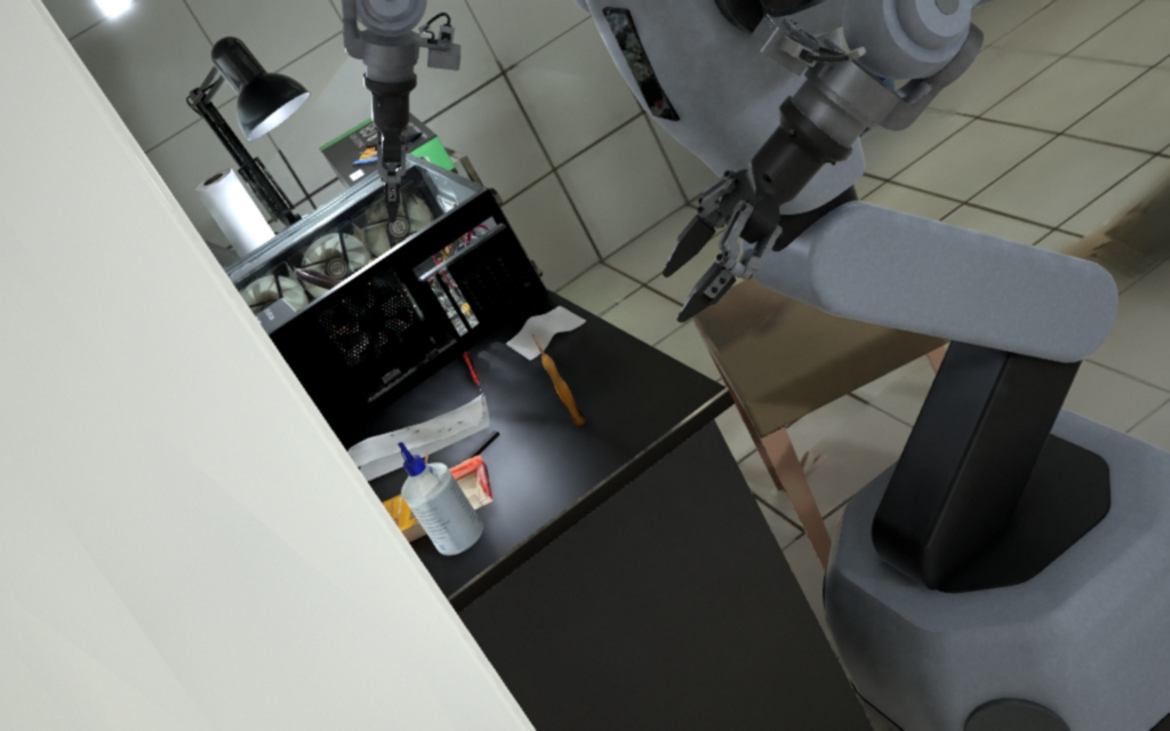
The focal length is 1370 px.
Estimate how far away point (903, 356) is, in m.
2.175
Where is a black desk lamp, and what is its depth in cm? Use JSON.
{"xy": [282, 93], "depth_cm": 205.3}
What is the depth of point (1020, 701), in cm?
177.8
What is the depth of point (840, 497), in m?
2.592
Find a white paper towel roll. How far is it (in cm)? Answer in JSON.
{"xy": [225, 200], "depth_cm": 224.9}
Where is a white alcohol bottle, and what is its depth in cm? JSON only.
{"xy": [433, 504], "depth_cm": 152.5}
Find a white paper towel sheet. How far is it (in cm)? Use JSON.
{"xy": [544, 330], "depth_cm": 189.5}
